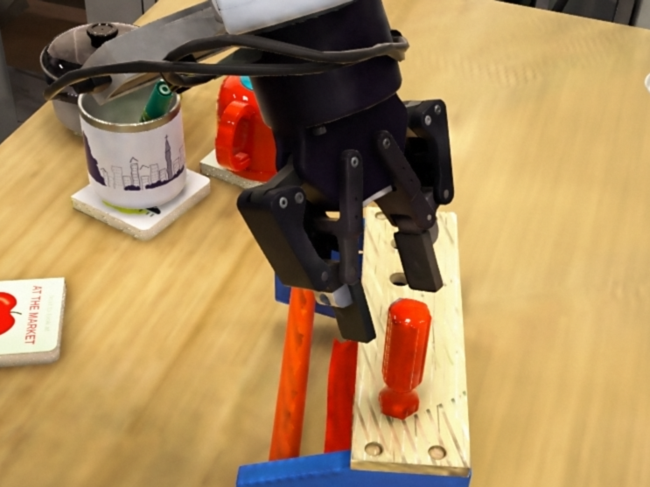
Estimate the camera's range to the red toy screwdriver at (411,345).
21.6 inches

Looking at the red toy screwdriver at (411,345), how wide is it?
1.0 inches

